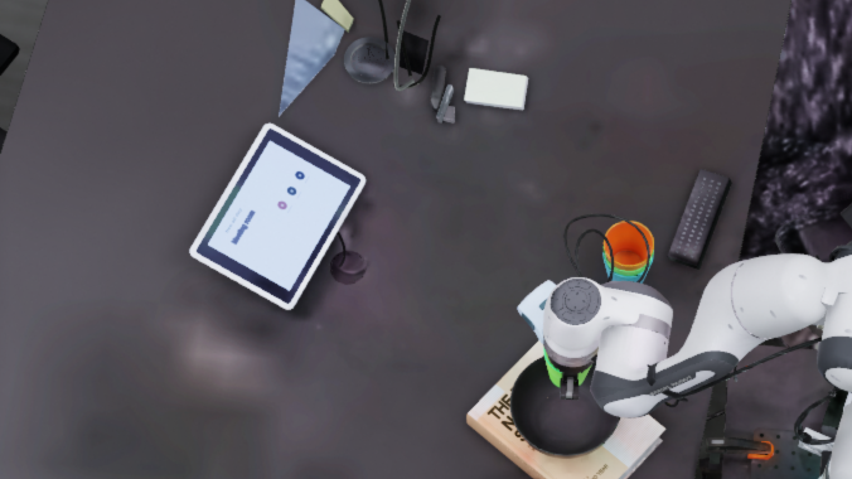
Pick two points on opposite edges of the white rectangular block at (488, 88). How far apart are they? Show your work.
Real span ≈ 9.8 cm
Edges: (466, 85), (525, 93)
Span in the image = sqrt((525 - 466)^2 + (93 - 85)^2) = 60 px
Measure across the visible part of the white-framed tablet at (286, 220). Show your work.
Real span ≈ 18.7 cm
Edges: (227, 186), (329, 245)
Span in the image = sqrt((329 - 227)^2 + (245 - 186)^2) = 118 px
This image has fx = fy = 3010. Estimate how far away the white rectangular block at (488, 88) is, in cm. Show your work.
Depth = focal length * real span / span in the image = 3010 * 9.8 / 60 = 491.6 cm
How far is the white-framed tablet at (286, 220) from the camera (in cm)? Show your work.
Depth = focal length * real span / span in the image = 3010 * 18.7 / 118 = 477.0 cm
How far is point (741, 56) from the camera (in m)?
4.95
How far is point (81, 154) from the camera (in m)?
4.88
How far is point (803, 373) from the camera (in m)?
4.70
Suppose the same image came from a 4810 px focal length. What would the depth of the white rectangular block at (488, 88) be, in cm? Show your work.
Depth = focal length * real span / span in the image = 4810 * 9.8 / 60 = 785.6 cm
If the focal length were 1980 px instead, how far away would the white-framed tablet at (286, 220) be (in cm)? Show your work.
Depth = focal length * real span / span in the image = 1980 * 18.7 / 118 = 313.8 cm
